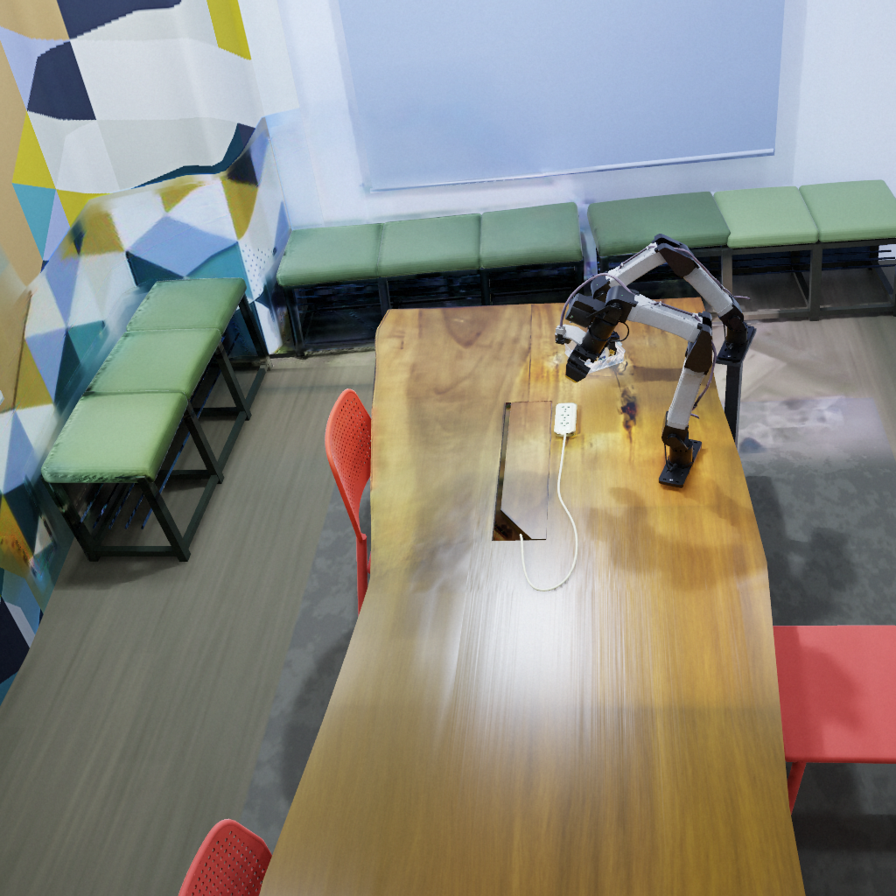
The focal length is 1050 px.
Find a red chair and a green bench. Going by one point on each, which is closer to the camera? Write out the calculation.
Red chair: pixel (341, 437), depth ≈ 318.1 cm
Green bench: pixel (540, 258), depth ≈ 460.6 cm
Comparison: 318.1 < 460.6
Answer: red chair
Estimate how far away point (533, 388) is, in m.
3.299
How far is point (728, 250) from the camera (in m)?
4.543
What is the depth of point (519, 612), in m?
2.574
